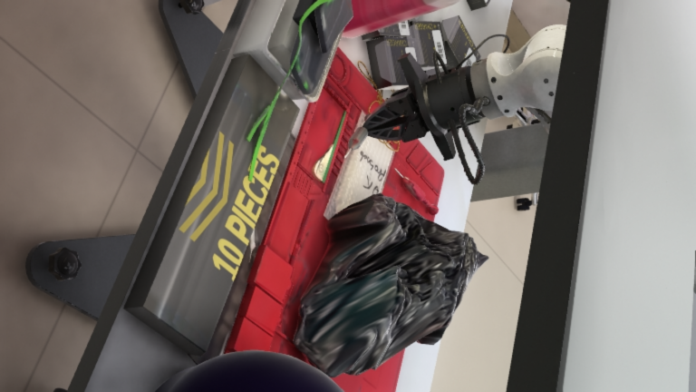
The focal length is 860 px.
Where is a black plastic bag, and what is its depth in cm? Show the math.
Location: (388, 259)
Edge pixels: (317, 266), (446, 327)
Size in the image = sqrt((446 - 317)**2 + (327 - 266)**2) = 143 px
Physical size ~ 18.4 cm
Distance = focal length * physical size / size in the image = 860 * 18.4 / 143 = 110.7 cm
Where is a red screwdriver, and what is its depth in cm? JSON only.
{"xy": [415, 190], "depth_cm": 131.8}
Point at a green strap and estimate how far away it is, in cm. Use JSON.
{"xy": [270, 107], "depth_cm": 102.8}
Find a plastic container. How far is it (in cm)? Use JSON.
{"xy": [257, 31], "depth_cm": 105.0}
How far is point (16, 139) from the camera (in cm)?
175.4
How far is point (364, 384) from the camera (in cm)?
117.8
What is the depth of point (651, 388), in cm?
67.5
